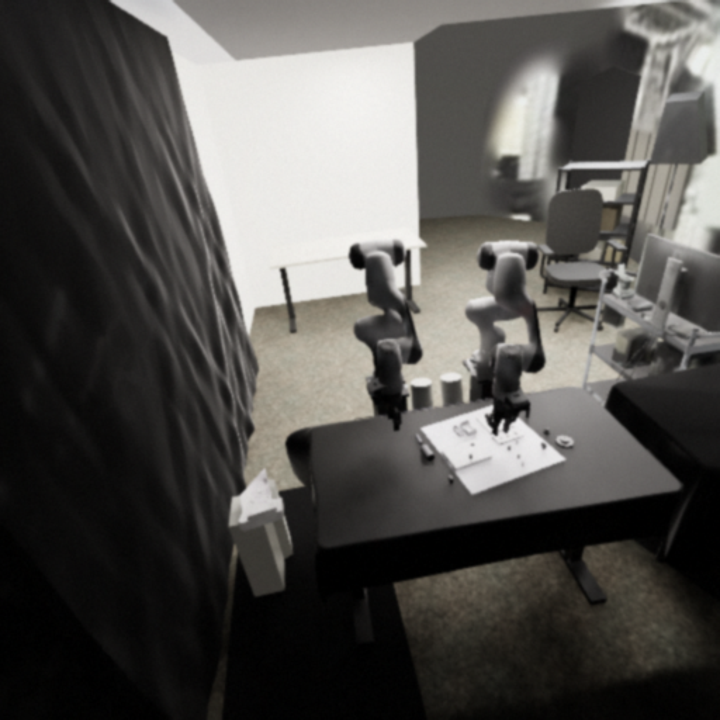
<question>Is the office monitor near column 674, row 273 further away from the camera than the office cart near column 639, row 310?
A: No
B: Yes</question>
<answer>A</answer>
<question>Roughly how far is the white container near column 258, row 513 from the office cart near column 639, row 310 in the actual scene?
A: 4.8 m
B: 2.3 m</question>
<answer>B</answer>
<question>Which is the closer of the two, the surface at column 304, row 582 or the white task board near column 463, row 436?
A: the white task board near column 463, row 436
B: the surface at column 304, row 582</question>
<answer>A</answer>
